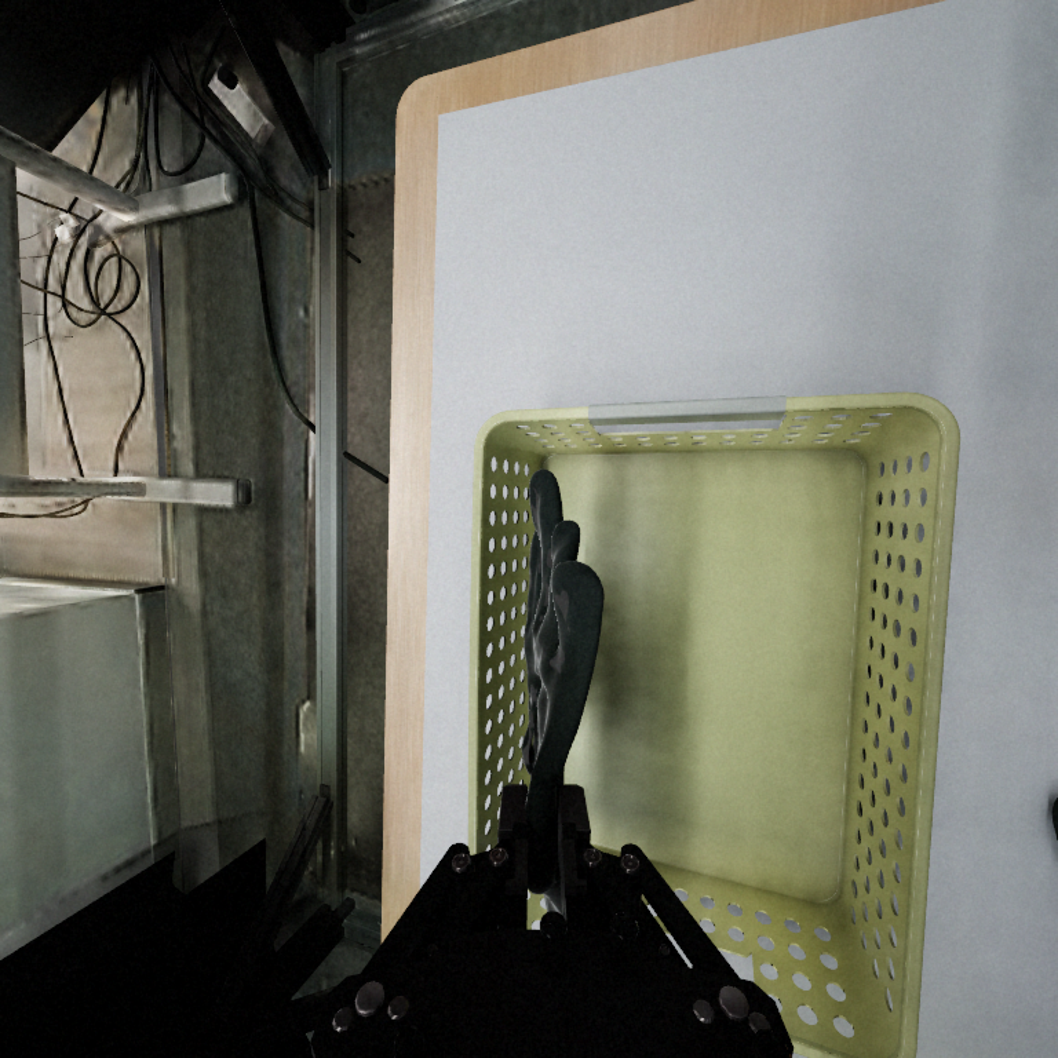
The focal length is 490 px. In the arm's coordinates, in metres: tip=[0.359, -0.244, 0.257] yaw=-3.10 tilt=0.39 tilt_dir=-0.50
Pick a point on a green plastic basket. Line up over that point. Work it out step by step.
Green plastic basket: pixel (679, 769)
Where the gripper would land: (619, 655)
Gap right in the image ≈ 0.038 m
Gap up in the image ≈ -0.069 m
Image right, in the arm's axes = (cos(yaw), sin(yaw)) = (cos(-3.10), sin(-3.10)) = (-0.999, -0.042)
Image up, in the arm's axes = (-sin(yaw), cos(yaw)) = (0.042, -0.999)
Move = gap right × image right + gap up × image up = 0.038 × (-0.999, -0.042) + (-0.069) × (0.042, -0.999) = (-0.041, 0.067) m
Goal = tip + move = (0.359, -0.244) + (-0.041, 0.067) = (0.318, -0.177) m
Length of the move = √((-0.041)² + 0.067²) = 0.079 m
Already lined up (within 0.02 m)? 0.079 ≥ 0.02, so no
